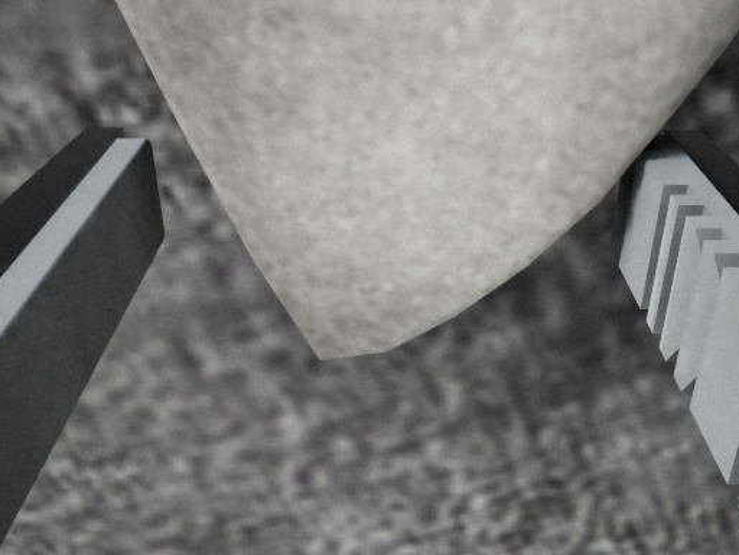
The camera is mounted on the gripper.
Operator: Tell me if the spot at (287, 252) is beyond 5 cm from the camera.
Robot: Yes.
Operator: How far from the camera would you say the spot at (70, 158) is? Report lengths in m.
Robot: Around 0.073 m.
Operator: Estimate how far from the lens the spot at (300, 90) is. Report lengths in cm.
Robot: Around 7.1 cm.
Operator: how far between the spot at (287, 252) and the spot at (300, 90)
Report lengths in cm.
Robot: Around 1.5 cm.
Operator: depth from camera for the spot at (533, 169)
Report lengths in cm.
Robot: Around 7.1 cm.
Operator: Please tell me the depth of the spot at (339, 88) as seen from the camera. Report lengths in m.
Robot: Around 0.070 m.
